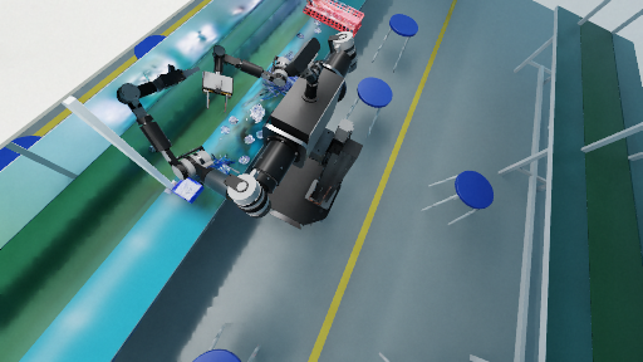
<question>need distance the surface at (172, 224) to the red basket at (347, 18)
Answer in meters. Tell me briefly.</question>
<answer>~1.84 meters</answer>
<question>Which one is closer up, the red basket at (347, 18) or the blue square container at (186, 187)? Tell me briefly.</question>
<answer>Pretty sure it's the blue square container.</answer>
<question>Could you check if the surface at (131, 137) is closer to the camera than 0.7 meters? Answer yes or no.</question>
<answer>no</answer>
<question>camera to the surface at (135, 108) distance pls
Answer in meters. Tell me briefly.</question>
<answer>Looks like 0.89 meters.</answer>
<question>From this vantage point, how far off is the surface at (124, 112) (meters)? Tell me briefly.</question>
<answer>Maybe 1.27 meters.</answer>
